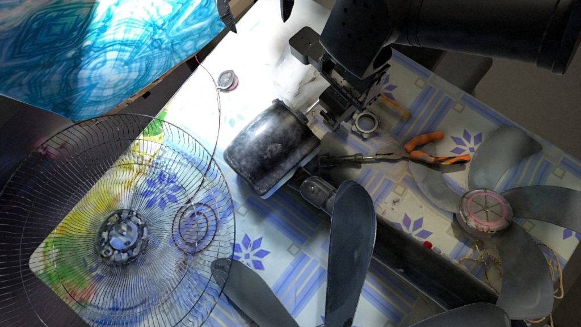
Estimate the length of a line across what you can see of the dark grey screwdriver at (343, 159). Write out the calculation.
Real span ≈ 13.7 cm
Endpoints: (319, 161), (382, 157)
Span in pixels = √((382 − 319)² + (161 − 157)²) = 63 px
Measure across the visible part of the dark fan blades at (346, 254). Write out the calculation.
Real span ≈ 7.9 cm
Endpoints: (328, 252), (371, 258)
Span in pixels = √((371 − 328)² + (258 − 252)²) = 43 px
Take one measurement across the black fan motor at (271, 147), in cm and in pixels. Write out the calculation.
Real span ≈ 18.1 cm
Endpoints: (240, 177), (306, 117)
Span in pixels = √((306 − 240)² + (177 − 117)²) = 89 px
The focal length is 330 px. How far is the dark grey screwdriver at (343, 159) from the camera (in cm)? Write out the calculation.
Distance = focal length × real span ÷ span in pixels = 330 × 13.7 ÷ 63 = 71.8 cm
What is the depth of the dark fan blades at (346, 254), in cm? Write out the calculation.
Distance = focal length × real span ÷ span in pixels = 330 × 7.9 ÷ 43 = 60.6 cm
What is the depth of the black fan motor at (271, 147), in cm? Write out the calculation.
Distance = focal length × real span ÷ span in pixels = 330 × 18.1 ÷ 89 = 67.1 cm
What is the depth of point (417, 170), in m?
0.702
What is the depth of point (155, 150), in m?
0.733
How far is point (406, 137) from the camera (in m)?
0.733
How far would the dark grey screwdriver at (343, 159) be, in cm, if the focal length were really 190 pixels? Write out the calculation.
Distance = focal length × real span ÷ span in pixels = 190 × 13.7 ÷ 63 = 41.3 cm
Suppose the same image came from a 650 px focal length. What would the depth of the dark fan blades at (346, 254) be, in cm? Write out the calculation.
Distance = focal length × real span ÷ span in pixels = 650 × 7.9 ÷ 43 = 119.4 cm
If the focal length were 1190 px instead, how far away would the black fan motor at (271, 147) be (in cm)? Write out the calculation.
Distance = focal length × real span ÷ span in pixels = 1190 × 18.1 ÷ 89 = 242.0 cm
